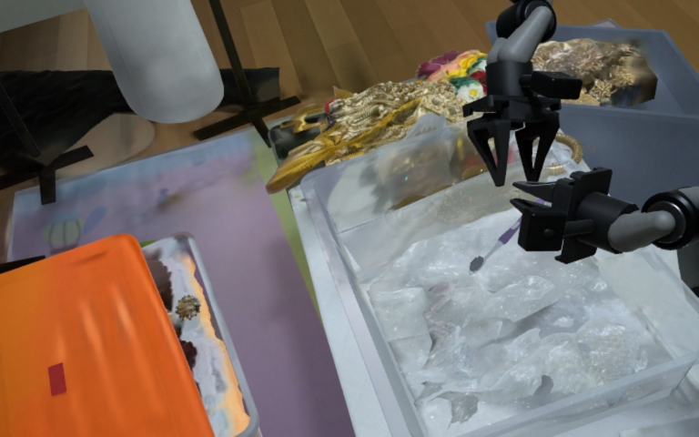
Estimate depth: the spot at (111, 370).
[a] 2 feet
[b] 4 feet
[b] 4 feet
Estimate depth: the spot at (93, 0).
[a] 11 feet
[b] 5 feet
[b] 5 feet
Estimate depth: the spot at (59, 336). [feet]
4 feet.
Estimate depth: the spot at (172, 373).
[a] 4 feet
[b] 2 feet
[a] 4 feet
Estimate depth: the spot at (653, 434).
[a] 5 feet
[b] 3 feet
[b] 3 feet
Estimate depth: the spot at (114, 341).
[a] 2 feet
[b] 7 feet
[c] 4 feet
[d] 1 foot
[c] 4 feet
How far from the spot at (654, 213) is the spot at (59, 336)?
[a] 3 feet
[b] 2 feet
[a] 3 feet
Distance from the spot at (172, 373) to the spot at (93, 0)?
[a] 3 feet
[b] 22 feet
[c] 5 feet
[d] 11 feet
[a] 3 feet
